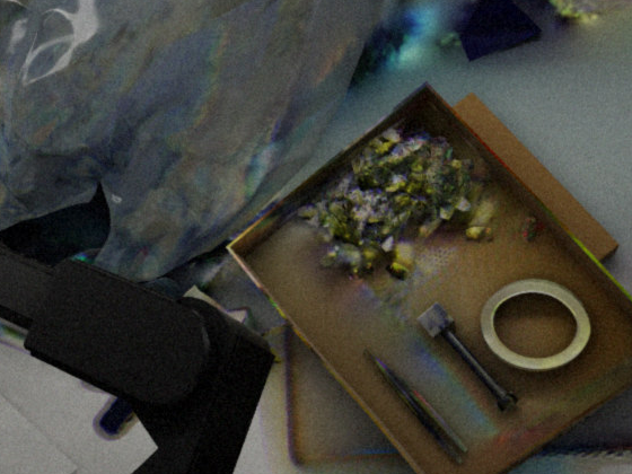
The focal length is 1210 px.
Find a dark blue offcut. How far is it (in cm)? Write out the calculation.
Position in the image: (485, 26)
Edges: (461, 34), (521, 9)
Apparent size = √((521 - 461)² + (34 - 9)²) = 65 px
True size ≈ 6.9 cm
Depth = focal length × true size / apparent size = 1210 × 6.9 / 65 = 128.4 cm
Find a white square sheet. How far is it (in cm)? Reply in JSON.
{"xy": [2, 442], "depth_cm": 126.8}
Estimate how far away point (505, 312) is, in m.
1.20
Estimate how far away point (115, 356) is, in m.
0.92
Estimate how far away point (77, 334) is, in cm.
94.7
